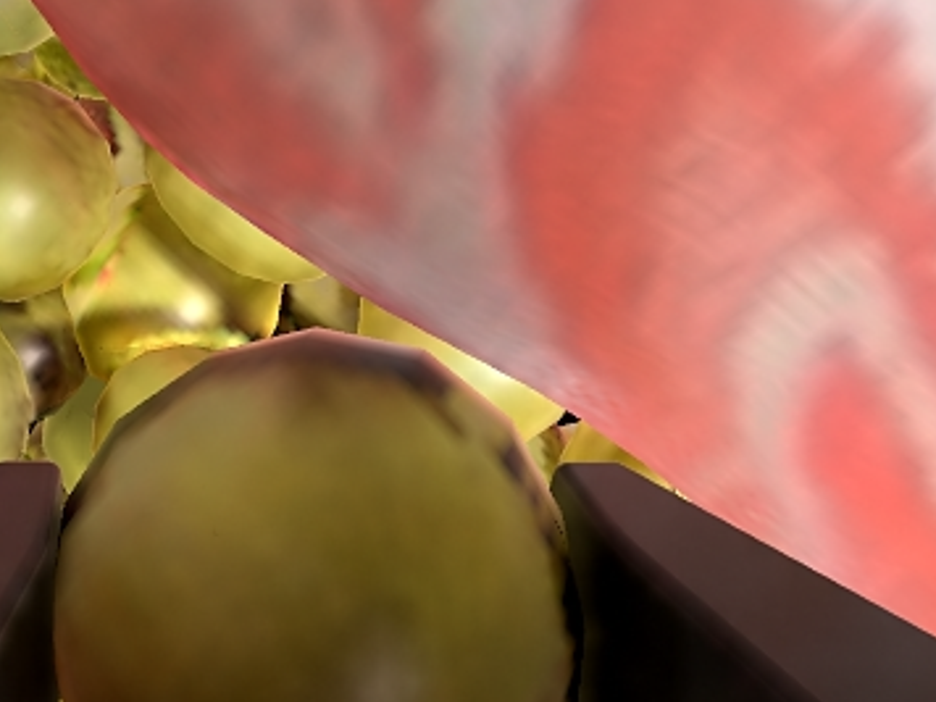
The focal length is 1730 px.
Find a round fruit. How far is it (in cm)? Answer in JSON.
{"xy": [374, 687], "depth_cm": 8.9}
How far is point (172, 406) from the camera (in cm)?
9.8
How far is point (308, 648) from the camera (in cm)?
8.9
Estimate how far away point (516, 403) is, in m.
0.239
